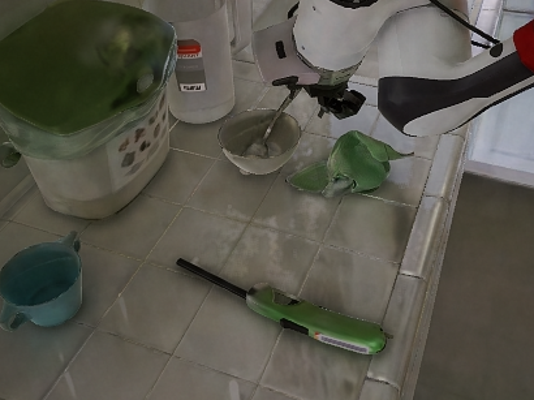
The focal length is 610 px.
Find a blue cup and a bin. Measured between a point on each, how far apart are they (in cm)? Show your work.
Blue cup: at (31, 278), depth: about 77.4 cm
Bin: at (108, 61), depth: about 81.3 cm
Offset across the image: about 29.4 cm
Depth offset = 81.3 - 77.4 = 3.9 cm
Distance = sqrt(offset across the image^2 + depth offset^2) = sqrt(29.4^2 + 3.9^2) = 29.7 cm
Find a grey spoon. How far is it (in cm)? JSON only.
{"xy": [259, 153], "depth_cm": 96.9}
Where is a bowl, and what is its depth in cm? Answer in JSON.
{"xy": [287, 132], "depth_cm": 98.2}
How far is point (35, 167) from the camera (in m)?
0.820
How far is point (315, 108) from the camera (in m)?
1.089
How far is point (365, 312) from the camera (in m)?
0.761
